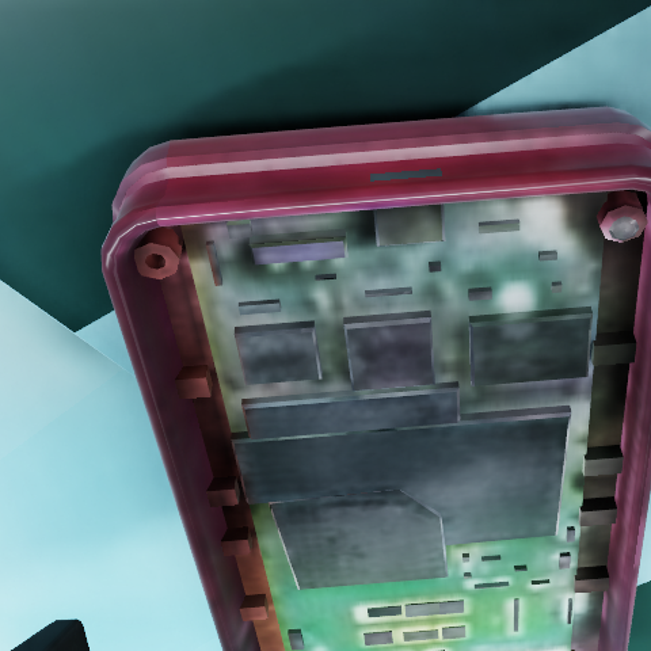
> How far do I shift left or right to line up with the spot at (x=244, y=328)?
0.8 inches to the left
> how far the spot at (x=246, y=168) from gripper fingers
2.2 inches
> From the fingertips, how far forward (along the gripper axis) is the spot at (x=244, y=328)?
0.4 inches
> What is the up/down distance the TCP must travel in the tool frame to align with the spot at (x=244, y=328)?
1.3 inches up
